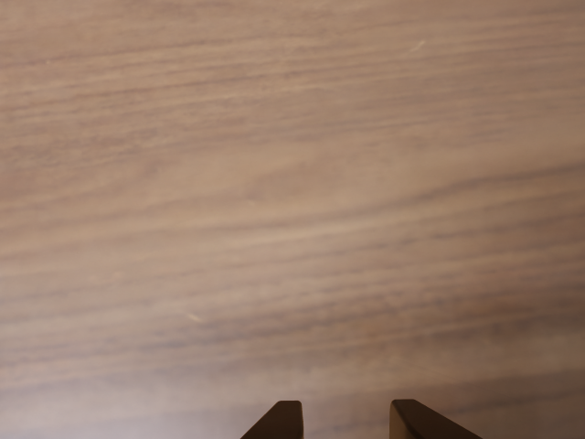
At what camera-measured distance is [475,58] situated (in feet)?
0.79

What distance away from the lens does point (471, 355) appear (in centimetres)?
20.9

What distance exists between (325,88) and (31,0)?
0.13 meters

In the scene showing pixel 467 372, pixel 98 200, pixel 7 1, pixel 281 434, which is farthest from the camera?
pixel 7 1

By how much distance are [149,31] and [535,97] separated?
156 millimetres

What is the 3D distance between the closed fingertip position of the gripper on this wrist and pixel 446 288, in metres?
0.12

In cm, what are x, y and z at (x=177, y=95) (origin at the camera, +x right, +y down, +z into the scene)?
(-4.5, -4.9, 24.0)

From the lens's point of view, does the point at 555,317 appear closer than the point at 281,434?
No

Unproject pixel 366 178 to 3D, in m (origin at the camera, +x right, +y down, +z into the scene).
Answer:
(0.028, -0.015, 0.228)

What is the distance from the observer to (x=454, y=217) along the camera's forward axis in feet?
0.73

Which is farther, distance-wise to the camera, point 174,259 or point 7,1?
point 7,1

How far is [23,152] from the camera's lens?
0.773 ft

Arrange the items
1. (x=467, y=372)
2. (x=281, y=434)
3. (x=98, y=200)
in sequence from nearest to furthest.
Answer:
(x=281, y=434), (x=467, y=372), (x=98, y=200)

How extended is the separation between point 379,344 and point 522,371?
0.161ft

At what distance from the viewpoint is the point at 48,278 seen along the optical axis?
22.1cm

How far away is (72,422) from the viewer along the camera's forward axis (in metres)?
0.21

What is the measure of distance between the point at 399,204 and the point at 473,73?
6.2cm

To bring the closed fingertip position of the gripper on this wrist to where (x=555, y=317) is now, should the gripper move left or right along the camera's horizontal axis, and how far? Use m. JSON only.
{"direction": "right", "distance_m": 0.083}

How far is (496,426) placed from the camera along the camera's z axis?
202mm

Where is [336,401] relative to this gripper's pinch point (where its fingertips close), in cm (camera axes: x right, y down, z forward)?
(0.6, 2.5, 10.1)

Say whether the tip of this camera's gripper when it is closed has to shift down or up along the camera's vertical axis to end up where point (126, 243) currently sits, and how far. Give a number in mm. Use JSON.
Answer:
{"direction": "up", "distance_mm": 28}

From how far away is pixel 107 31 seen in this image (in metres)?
0.25

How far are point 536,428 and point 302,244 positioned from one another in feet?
0.33

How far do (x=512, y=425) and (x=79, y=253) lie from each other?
164mm

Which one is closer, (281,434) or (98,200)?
(281,434)

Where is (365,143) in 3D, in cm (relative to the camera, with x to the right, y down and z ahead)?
(2.8, -2.9, 23.2)

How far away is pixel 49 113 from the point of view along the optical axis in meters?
0.24
